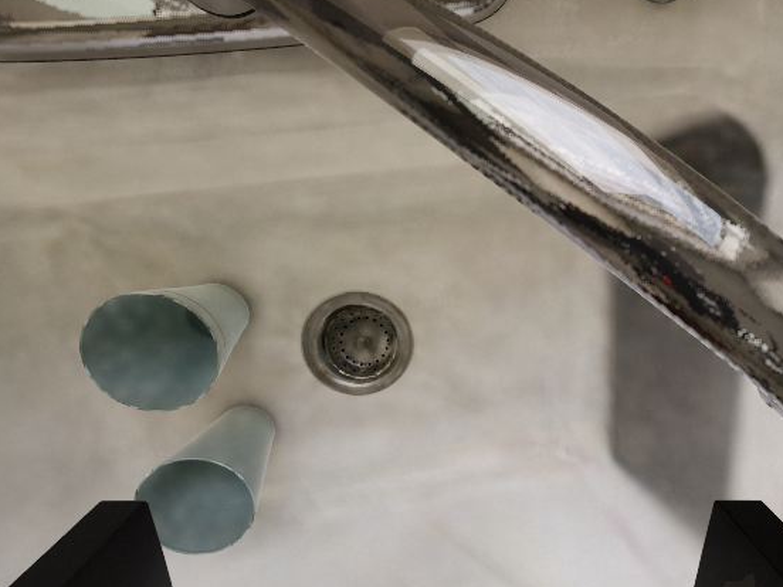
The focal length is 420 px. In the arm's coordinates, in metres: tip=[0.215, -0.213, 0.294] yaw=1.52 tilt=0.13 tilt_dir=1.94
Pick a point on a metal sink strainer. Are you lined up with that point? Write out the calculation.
Metal sink strainer: pixel (370, 340)
Where the gripper would land: (402, 264)
Error right in the image ≈ -0.038 m
Error up in the image ≈ -0.090 m
Image right, in the arm's axes = (cos(yaw), sin(yaw)) = (cos(1.52), sin(1.52)) = (0.051, 0.999)
Image up, in the arm's axes = (-sin(yaw), cos(yaw)) = (-0.999, 0.051)
Move = error right × image right + error up × image up = -0.038 × (0.051, 0.999) + (-0.090) × (-0.999, 0.051) = (0.088, -0.043) m
Target = tip + move = (0.215, -0.213) + (0.088, -0.043) = (0.303, -0.256) m
Distance to move = √(0.088² + (-0.043)²) = 0.098 m
Lined up (within 0.02 m)? 0.098 ≥ 0.02, so no
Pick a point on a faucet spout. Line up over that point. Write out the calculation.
Faucet spout: pixel (725, 255)
Where the gripper would land: (402, 264)
Error right in the image ≈ 0.063 m
Error up in the image ≈ 0.043 m
Image right, in the arm's axes = (cos(yaw), sin(yaw)) = (cos(1.52), sin(1.52)) = (0.051, 0.999)
Image up, in the arm's axes = (-sin(yaw), cos(yaw)) = (-0.999, 0.051)
Move = error right × image right + error up × image up = 0.063 × (0.051, 0.999) + 0.043 × (-0.999, 0.051) = (-0.040, 0.065) m
Target = tip + move = (0.215, -0.213) + (-0.040, 0.065) = (0.175, -0.148) m
Distance to move = √((-0.040)² + 0.065²) = 0.076 m
Lined up before the move (within 0.02 m)? 0.076 ≥ 0.02, so no
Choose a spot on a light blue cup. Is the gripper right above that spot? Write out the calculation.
Light blue cup: pixel (203, 495)
Where the gripper would land: (402, 264)
Error right in the image ≈ -0.190 m
Error up in the image ≈ -0.202 m
Image right, in the arm's axes = (cos(yaw), sin(yaw)) = (cos(1.52), sin(1.52)) = (0.051, 0.999)
Image up, in the arm's axes = (-sin(yaw), cos(yaw)) = (-0.999, 0.051)
Move = error right × image right + error up × image up = -0.190 × (0.051, 0.999) + (-0.202) × (-0.999, 0.051) = (0.192, -0.200) m
Target = tip + move = (0.215, -0.213) + (0.192, -0.200) = (0.407, -0.413) m
Distance to move = √(0.192² + (-0.200)²) = 0.277 m
Lined up (within 0.02 m)? 0.277 ≥ 0.02, so no
